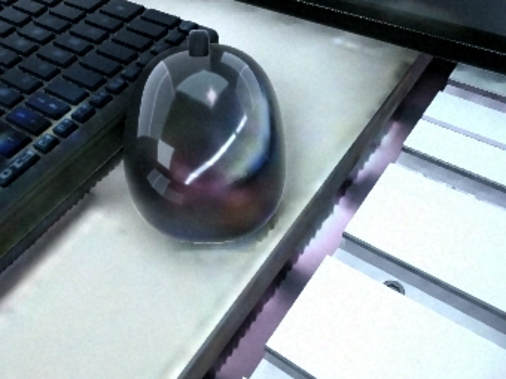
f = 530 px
Need depth of the mouse at pixel (231, 140) from the camera. Use cm. Answer in a sentence.
Answer:
The camera sees the mouse at pixel (231, 140) at a depth of 13.8 centimetres.
How wide is the mouse at pixel (231, 140), so I know how far to open the claw in cm? Answer in a sentence.
Answer:
A gripper closing on the mouse at pixel (231, 140) needs an opening of about 4.7 centimetres.
